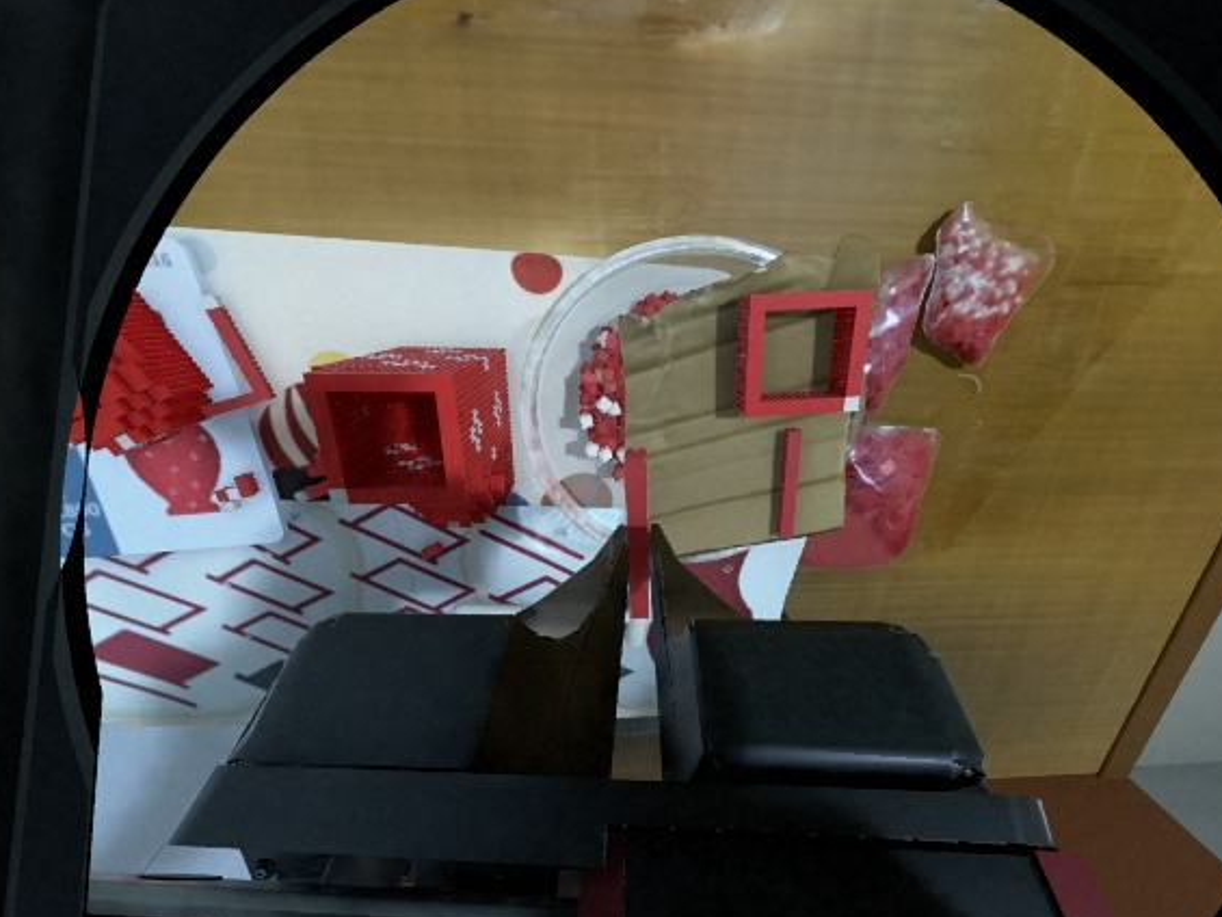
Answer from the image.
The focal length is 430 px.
Side to side, the width of the red square brick ring is about 6 centimeters.
Looking through the camera, the red square brick ring is about 20 centimeters away.
